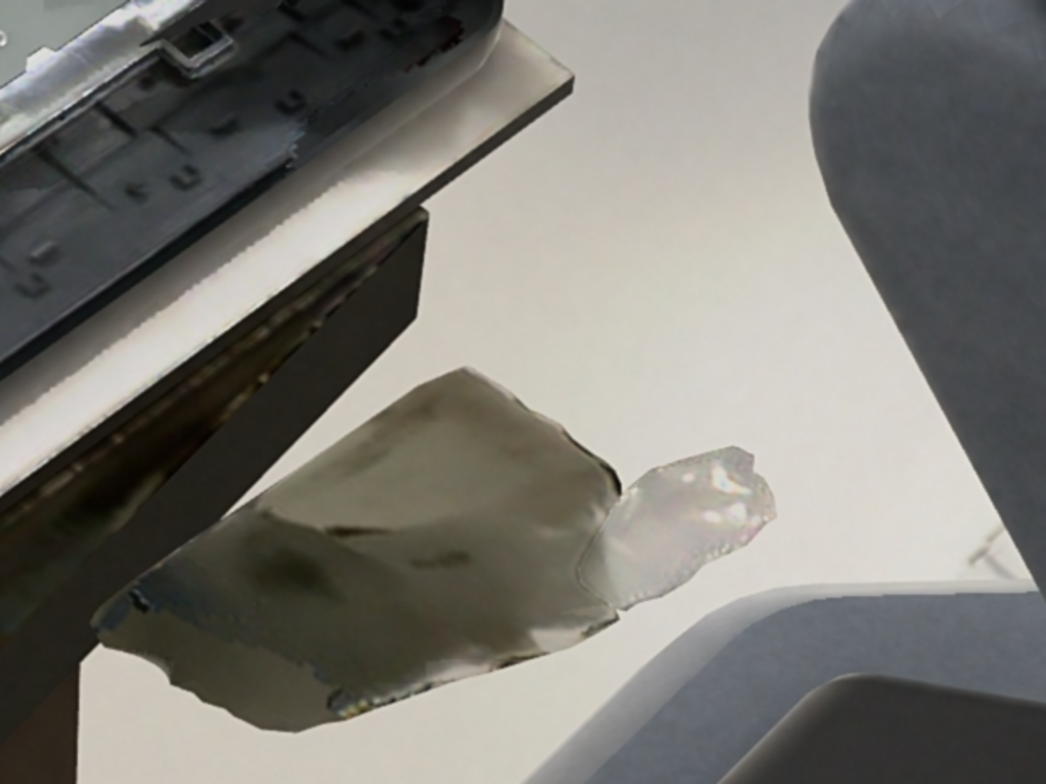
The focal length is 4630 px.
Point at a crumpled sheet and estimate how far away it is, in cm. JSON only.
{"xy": [360, 556], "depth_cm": 133.0}
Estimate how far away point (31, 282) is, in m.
1.284
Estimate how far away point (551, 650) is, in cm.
136.6
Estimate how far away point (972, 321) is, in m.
1.282
